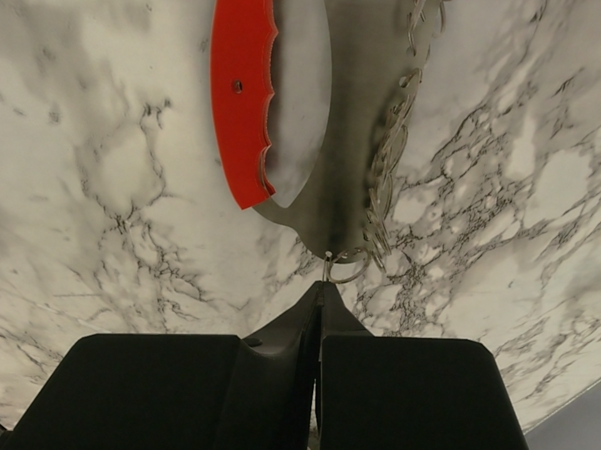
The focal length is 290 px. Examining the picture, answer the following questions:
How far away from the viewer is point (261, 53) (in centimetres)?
12.0

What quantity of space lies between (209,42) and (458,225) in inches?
6.99

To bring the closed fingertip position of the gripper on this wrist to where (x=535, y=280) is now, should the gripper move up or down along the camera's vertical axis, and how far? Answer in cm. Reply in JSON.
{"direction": "down", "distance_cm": 2.2}

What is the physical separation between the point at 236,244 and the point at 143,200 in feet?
0.191

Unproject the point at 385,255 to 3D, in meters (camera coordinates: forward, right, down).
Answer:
(0.208, 0.064, 0.023)

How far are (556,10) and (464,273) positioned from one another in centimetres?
17.0

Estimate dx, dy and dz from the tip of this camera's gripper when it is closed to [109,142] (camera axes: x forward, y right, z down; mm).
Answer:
(20, -107, -67)

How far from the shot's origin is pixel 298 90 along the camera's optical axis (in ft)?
0.470

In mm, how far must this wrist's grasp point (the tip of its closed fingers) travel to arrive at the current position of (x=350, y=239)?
23

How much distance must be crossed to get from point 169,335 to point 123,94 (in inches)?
5.83

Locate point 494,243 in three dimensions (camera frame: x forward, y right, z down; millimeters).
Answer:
(199, 144, 14)

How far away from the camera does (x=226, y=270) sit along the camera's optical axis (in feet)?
0.716

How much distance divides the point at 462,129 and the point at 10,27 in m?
0.207

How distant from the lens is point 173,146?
16.4 centimetres

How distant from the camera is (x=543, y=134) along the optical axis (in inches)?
5.89

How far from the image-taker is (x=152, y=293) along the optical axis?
0.766ft

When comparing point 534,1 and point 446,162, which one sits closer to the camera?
point 534,1

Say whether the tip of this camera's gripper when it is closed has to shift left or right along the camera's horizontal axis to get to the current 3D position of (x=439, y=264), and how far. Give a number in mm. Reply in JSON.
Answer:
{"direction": "right", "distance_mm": 96}

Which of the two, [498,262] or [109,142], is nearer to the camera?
[109,142]

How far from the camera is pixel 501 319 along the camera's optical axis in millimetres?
255

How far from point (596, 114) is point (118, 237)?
291mm

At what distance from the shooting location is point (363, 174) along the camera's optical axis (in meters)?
0.126

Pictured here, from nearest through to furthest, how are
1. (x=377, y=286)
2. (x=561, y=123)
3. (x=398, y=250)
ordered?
(x=561, y=123) < (x=398, y=250) < (x=377, y=286)

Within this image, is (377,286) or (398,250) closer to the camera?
(398,250)

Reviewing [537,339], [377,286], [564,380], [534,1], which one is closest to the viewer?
[534,1]

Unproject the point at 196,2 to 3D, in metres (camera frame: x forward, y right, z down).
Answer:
(0.126, -0.041, -0.090)

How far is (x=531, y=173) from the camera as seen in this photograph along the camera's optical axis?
0.164 m
